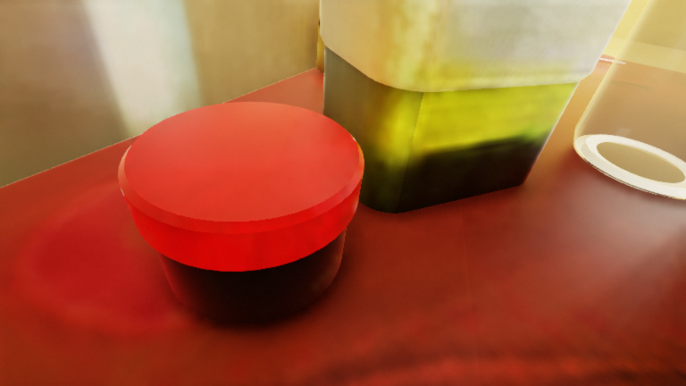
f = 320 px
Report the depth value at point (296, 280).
Estimated at 7.5 centimeters.
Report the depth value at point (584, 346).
Estimated at 8.7 centimeters.
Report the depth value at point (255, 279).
Estimated at 6.9 centimeters.
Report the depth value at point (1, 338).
Estimated at 7.4 centimeters.
